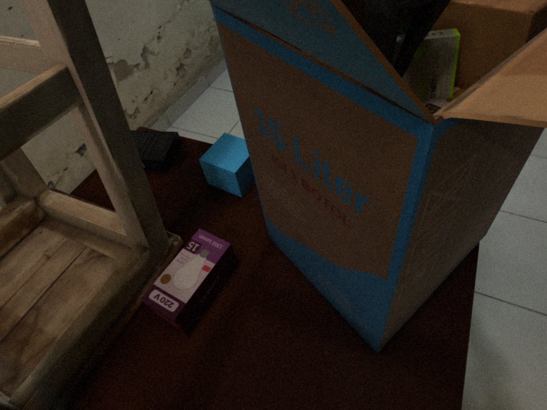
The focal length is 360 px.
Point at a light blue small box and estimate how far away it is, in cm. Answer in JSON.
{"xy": [227, 154], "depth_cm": 70.6}
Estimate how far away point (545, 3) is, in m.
0.356
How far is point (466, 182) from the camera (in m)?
0.316
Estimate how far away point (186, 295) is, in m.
0.523
